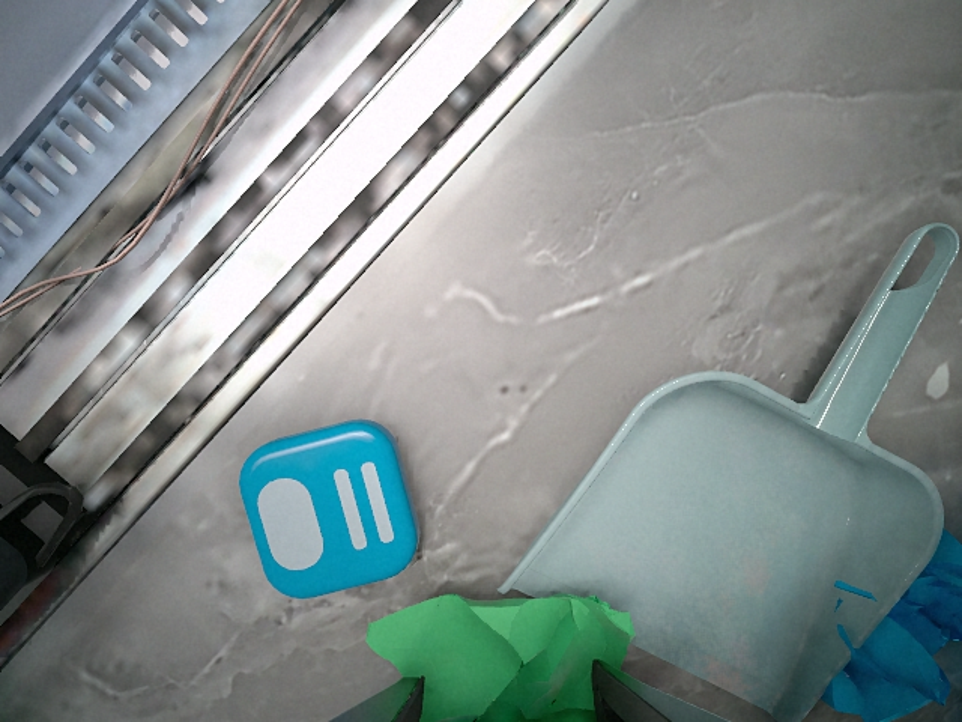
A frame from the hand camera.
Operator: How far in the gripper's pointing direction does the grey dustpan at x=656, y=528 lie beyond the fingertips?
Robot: 0.5 centimetres
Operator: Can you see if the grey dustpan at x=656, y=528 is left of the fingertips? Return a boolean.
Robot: false
